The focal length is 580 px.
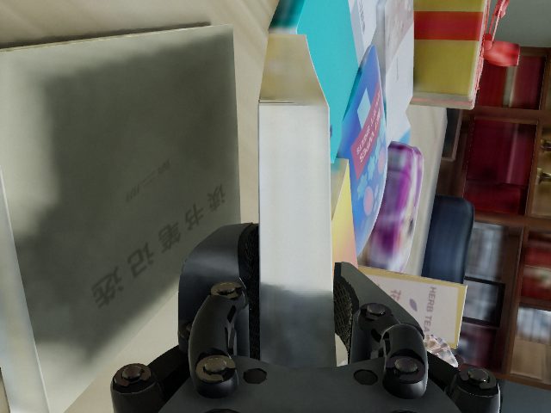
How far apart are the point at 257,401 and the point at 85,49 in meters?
0.152

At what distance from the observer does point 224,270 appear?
0.170m

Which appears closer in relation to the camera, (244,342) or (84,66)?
(244,342)

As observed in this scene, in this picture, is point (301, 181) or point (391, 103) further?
point (391, 103)

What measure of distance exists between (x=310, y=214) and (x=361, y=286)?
4.2 centimetres

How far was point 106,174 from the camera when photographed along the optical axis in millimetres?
244

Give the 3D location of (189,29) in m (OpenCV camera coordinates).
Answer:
(-0.043, -0.089, 0.290)

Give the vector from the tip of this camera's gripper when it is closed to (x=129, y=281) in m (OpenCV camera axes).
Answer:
(-0.076, 0.009, 0.052)

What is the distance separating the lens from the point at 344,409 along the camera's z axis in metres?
0.126

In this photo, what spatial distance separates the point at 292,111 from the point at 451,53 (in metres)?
0.788

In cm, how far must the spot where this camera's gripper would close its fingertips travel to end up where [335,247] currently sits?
37.7

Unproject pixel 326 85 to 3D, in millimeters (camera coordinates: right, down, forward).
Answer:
(45, -107, 511)

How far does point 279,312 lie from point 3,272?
0.104 metres

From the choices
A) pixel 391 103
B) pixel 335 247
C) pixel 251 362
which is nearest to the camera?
pixel 251 362

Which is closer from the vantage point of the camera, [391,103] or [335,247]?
[335,247]

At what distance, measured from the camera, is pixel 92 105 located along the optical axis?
0.748 feet

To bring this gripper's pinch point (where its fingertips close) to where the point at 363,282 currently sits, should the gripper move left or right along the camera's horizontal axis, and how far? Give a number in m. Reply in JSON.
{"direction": "right", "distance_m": 0.022}

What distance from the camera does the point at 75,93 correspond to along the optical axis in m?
0.217

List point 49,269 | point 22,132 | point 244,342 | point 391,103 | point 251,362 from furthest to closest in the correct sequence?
point 391,103
point 49,269
point 22,132
point 244,342
point 251,362

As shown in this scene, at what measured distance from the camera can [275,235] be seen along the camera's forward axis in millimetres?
163

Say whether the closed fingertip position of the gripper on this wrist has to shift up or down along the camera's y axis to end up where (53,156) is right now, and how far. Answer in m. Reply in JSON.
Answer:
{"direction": "up", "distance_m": 0.044}

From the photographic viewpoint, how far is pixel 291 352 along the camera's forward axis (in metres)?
0.179

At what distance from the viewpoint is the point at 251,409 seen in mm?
125

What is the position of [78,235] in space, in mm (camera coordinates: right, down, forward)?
(-79, 12, 232)

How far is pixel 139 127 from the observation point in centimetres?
26.3

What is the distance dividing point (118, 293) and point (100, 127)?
7.7 cm

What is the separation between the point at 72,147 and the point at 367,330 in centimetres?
13.2
